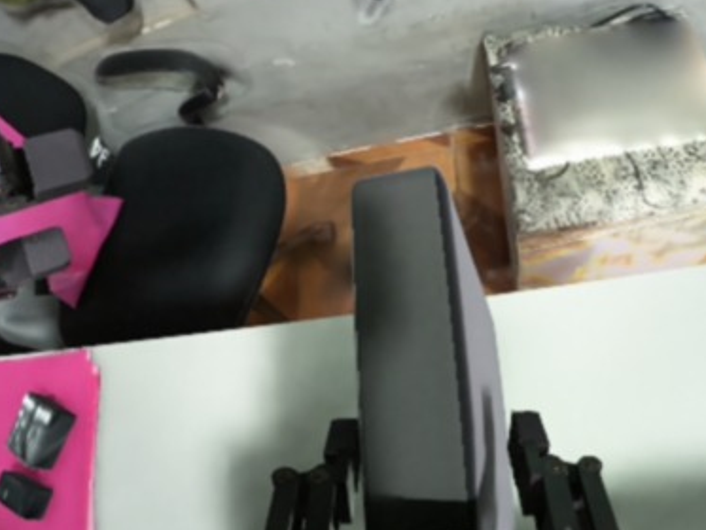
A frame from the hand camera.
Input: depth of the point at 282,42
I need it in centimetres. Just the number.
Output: 98.2
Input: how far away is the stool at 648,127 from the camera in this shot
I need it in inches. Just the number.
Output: 29.4
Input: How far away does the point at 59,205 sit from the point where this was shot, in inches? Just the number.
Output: 37.0
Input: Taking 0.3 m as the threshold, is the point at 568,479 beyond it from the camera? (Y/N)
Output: N
